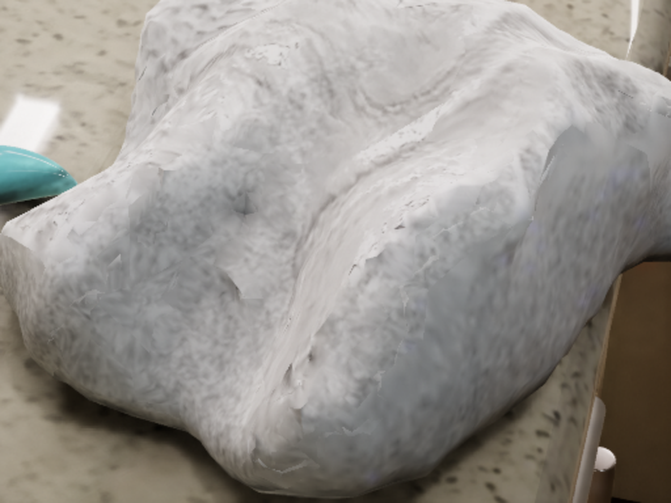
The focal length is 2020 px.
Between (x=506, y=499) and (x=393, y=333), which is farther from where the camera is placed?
(x=506, y=499)

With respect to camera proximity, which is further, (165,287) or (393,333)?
(165,287)

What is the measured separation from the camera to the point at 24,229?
0.451m

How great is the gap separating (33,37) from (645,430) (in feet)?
2.882

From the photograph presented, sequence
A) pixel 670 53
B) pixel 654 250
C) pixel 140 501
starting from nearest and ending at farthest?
pixel 140 501 < pixel 654 250 < pixel 670 53

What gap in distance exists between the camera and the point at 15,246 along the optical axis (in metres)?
0.449

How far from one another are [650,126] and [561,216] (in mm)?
37

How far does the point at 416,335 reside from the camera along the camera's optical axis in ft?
1.343

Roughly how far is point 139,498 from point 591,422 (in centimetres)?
17.2

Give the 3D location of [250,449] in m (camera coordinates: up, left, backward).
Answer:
(-0.041, 0.018, -0.418)

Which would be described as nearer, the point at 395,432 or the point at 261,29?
the point at 395,432

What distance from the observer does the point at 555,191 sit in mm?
428

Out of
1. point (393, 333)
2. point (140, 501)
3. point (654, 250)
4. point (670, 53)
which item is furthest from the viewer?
point (670, 53)

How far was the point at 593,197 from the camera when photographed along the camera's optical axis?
17.32 inches

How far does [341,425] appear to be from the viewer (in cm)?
40.5

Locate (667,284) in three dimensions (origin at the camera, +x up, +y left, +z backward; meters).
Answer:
(-0.021, -0.211, -1.280)

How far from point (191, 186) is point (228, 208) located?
0.036 ft

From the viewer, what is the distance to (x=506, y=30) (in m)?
0.456

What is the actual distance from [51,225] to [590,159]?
0.119m

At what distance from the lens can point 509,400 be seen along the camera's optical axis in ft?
1.434

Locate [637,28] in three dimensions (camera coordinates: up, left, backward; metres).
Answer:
(0.064, -0.086, -0.573)

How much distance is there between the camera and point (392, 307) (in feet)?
1.341

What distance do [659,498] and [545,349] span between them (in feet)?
3.286
